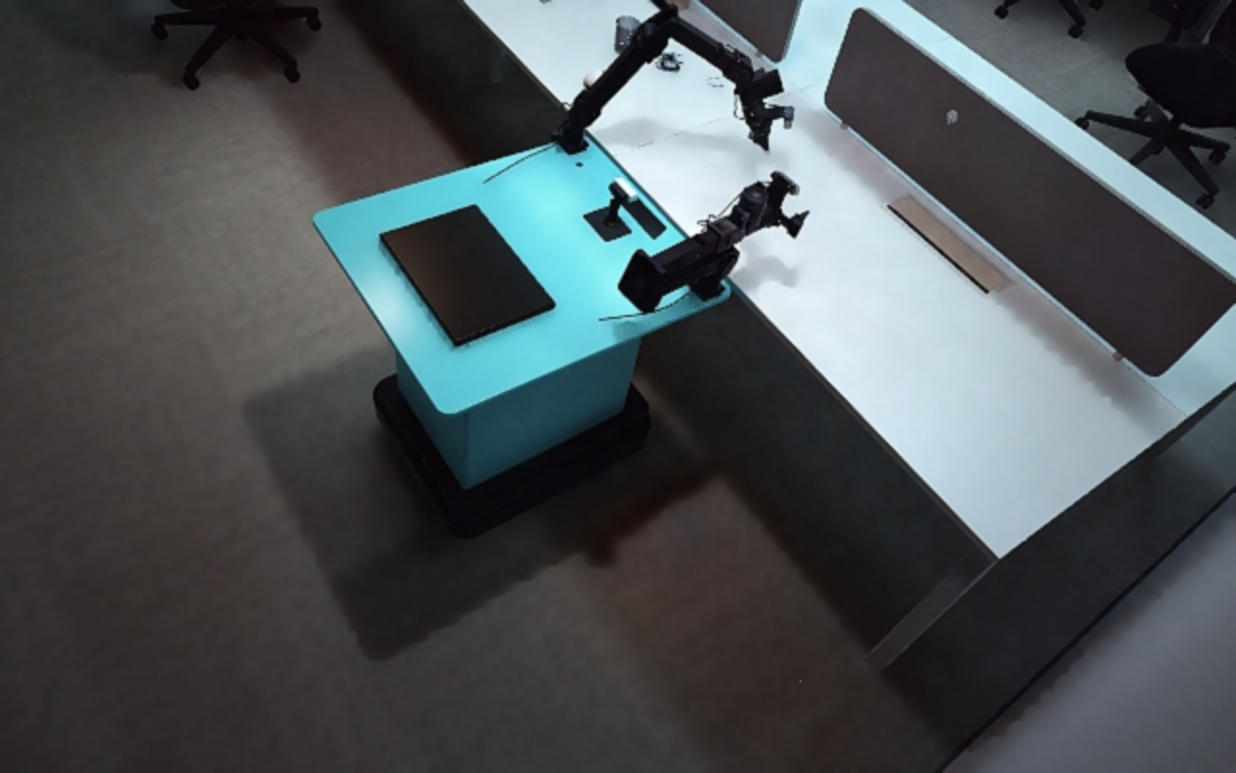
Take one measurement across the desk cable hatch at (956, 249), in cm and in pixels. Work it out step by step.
Physical span ≈ 35.8 cm
Endpoints: (899, 201), (998, 285)
Span in the image = sqrt((998 - 899)^2 + (285 - 201)^2) = 130 px
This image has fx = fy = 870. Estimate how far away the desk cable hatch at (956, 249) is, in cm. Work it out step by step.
Depth = focal length * physical span / span in the image = 870 * 35.8 / 130 = 239.6 cm
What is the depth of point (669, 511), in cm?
261.9
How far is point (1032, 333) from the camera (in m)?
2.171
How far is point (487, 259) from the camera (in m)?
2.060
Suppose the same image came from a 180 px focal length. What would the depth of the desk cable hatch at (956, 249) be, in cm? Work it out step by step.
Depth = focal length * physical span / span in the image = 180 * 35.8 / 130 = 49.6 cm
